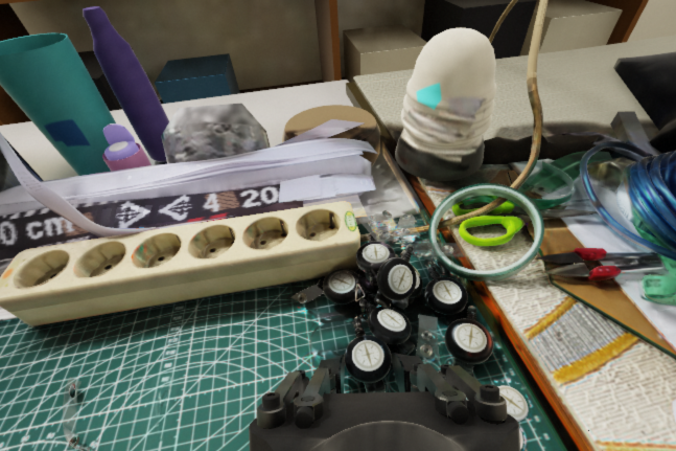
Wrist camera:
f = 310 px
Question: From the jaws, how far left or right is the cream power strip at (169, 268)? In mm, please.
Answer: left by 152 millimeters

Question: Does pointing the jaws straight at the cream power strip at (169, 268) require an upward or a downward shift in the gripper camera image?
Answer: up

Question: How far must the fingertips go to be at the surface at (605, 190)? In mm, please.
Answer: 282 millimeters

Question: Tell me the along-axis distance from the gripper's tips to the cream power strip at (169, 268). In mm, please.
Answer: 10 millimeters

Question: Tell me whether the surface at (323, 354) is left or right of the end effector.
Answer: left

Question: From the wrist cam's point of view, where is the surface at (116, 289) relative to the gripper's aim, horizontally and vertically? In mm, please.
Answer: left by 196 millimeters / up by 48 millimeters

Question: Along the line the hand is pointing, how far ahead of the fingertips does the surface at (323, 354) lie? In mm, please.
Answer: 8 millimeters

